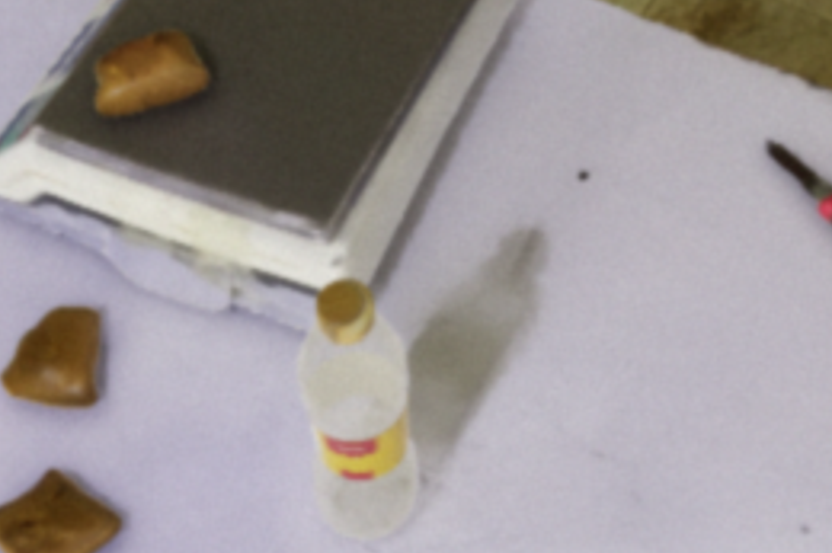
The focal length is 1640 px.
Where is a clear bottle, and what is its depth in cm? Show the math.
Pixel: (353, 497)
Edges: (313, 432), (408, 420)
Size in the image = √((408 - 313)² + (432 - 420)²) = 96 px
Physical size ≈ 5.6 cm
Distance = focal length × physical size / size in the image = 1640 × 5.6 / 96 = 95.7 cm
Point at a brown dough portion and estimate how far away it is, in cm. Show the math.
Pixel: (126, 75)
Edges: (99, 88), (197, 55)
Size in the image = √((197 - 99)² + (88 - 55)²) = 103 px
Physical size ≈ 7.0 cm
Distance = focal length × physical size / size in the image = 1640 × 7.0 / 103 = 111.5 cm
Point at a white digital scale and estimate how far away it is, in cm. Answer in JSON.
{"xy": [382, 39], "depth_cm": 115.3}
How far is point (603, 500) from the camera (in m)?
1.05
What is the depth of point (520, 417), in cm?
109.3
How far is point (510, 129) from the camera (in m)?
1.25
